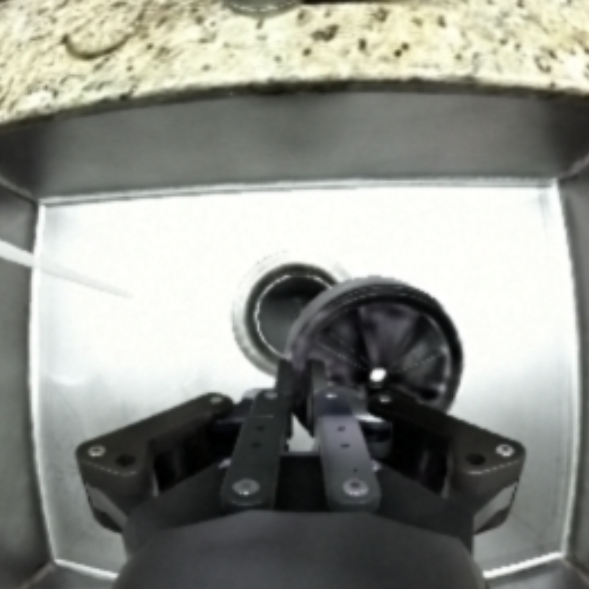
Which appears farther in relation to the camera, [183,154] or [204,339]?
[204,339]

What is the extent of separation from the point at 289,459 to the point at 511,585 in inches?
13.84

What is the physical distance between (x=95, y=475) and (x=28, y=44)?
0.918ft

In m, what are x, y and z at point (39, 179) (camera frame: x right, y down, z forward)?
(-0.228, -0.095, 0.307)

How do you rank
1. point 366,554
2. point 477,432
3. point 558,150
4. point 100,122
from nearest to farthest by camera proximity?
point 366,554
point 477,432
point 100,122
point 558,150

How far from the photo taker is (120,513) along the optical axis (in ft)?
0.302

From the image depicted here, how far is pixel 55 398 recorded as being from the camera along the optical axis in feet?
1.131

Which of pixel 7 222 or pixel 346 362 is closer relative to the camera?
pixel 346 362

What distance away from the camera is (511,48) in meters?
0.189

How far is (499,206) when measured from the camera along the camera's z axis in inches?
13.43

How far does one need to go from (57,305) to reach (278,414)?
31.4 cm

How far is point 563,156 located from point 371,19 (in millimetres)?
211

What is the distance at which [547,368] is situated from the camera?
1.067 ft

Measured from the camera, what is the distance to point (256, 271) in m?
0.351

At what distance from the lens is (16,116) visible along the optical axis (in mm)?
203

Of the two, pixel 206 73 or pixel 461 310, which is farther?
pixel 461 310

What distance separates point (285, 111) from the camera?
9.07 inches

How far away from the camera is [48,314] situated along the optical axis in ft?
1.154

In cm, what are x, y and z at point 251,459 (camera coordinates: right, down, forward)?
(-1.1, 4.2, 9.9)

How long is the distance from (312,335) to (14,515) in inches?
13.69

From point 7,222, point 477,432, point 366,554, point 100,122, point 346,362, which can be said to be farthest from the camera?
point 7,222

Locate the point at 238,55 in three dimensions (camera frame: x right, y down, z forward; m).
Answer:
(-0.032, -0.129, 0.196)

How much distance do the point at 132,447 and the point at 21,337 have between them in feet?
1.021
